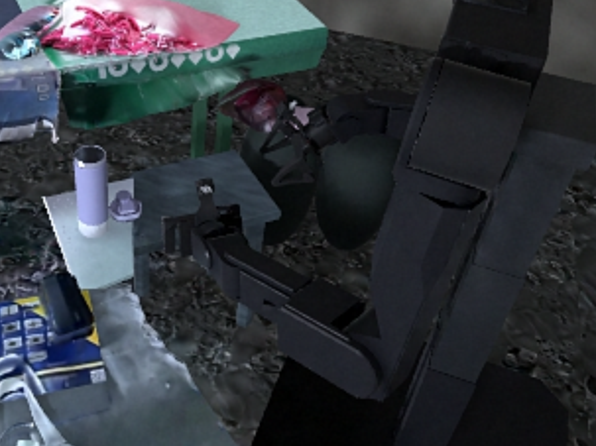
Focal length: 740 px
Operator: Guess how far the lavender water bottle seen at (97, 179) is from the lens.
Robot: Approx. 4.9 ft.
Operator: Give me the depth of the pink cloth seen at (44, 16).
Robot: Approx. 5.3 ft.
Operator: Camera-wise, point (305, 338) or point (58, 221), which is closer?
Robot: Point (305, 338).
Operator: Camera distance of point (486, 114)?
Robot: Approx. 2.4 ft.
